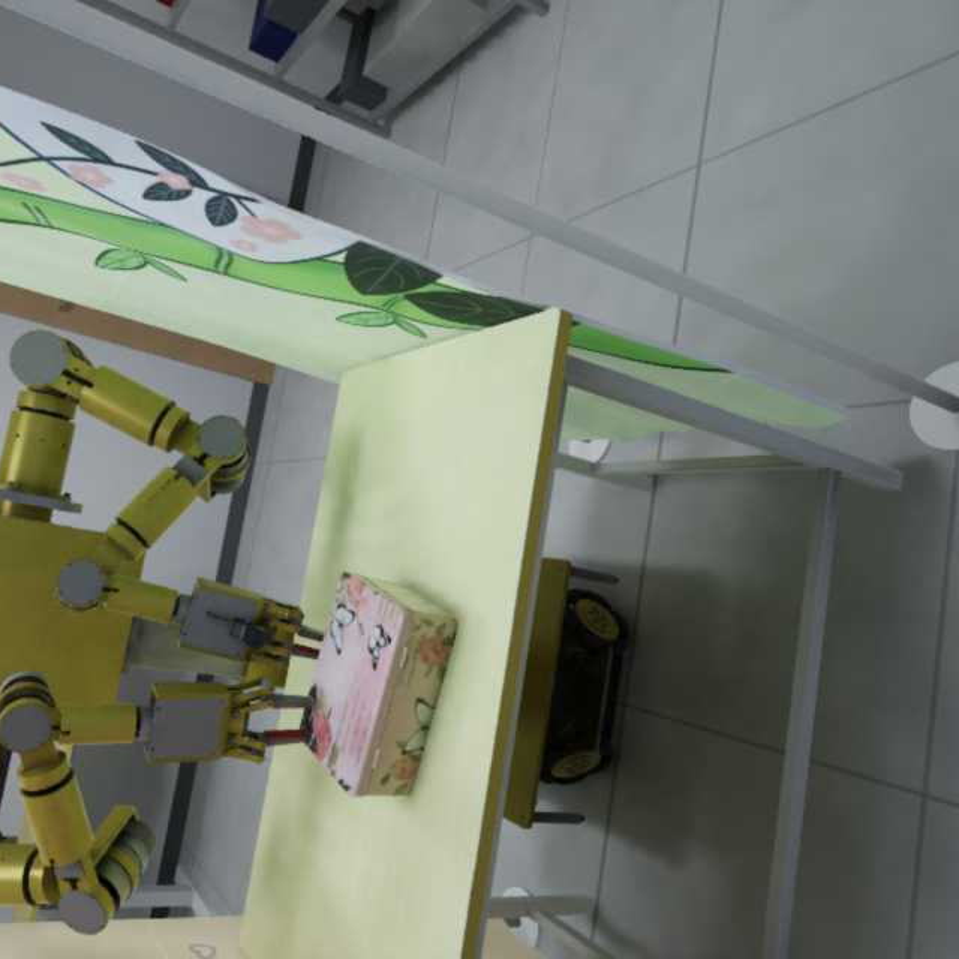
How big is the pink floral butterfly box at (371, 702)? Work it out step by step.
True span ≈ 26.9 cm
Edges: (347, 792), (403, 586)
Span in the image = √((403 − 347)² + (792 − 586)²) = 213 px
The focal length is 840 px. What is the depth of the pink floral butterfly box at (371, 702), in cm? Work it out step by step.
Distance = focal length × true span / span in the image = 840 × 26.9 / 213 = 106.1 cm
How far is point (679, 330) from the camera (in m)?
1.832
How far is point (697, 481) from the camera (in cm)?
170.3
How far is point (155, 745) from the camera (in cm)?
105.2
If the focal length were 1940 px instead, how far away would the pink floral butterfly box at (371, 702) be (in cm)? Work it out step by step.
Distance = focal length × true span / span in the image = 1940 × 26.9 / 213 = 245.0 cm
